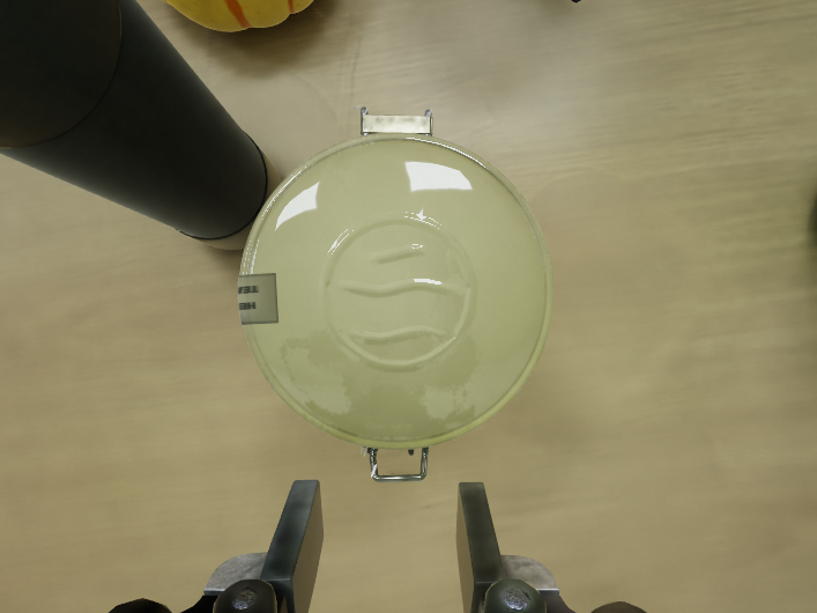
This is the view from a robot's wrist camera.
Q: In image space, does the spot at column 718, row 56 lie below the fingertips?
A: No.
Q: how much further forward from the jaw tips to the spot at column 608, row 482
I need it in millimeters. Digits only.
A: 150
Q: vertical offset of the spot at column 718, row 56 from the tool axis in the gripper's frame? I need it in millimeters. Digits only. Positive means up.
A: 154
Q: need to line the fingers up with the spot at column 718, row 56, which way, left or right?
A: right
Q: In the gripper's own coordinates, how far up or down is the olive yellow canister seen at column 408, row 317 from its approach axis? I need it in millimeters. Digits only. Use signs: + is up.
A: 52
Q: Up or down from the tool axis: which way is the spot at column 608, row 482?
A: down
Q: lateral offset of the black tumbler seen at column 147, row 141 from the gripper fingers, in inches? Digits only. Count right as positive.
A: -3.1
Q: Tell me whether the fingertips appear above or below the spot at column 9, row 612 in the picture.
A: Above.
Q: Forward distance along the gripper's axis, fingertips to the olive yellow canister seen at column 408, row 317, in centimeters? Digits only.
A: 1.7
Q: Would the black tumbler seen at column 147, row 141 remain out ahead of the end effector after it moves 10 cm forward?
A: No.
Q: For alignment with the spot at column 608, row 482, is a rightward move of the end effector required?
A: Yes.
